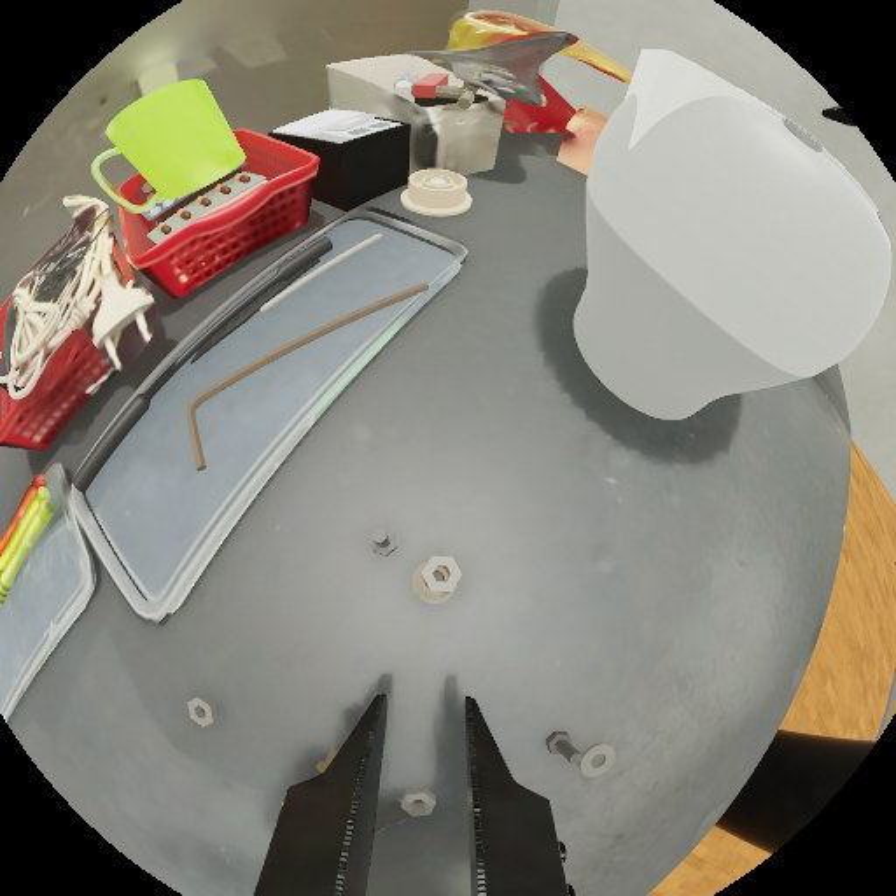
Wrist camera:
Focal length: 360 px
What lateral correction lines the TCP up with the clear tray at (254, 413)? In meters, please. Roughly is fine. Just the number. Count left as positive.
+0.08

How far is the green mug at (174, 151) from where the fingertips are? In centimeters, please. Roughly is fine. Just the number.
32

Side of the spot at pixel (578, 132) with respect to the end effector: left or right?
right

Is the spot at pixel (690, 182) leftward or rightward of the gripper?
right

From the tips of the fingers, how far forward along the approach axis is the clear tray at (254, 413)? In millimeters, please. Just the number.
80

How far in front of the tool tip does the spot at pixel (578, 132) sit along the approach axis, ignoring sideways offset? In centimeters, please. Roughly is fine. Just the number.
24

